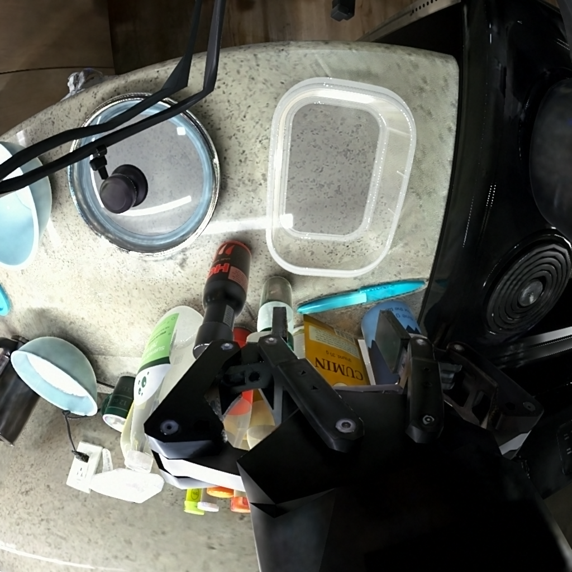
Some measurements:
how far away is the clear plastic container at pixel (315, 152) from the camera in this shot

roughly 277 mm

how far away is the dark sauce bottle at pixel (236, 270) from the camera in this shot

roughly 298 mm

how far away is pixel (527, 268) from the camera in this shot

roughly 299 mm

how far away is the light blue bowl at pixel (80, 405) from the camera in this shot

roughly 499 mm

how far away is pixel (4, 185) from the camera in this shot

roughly 65 mm

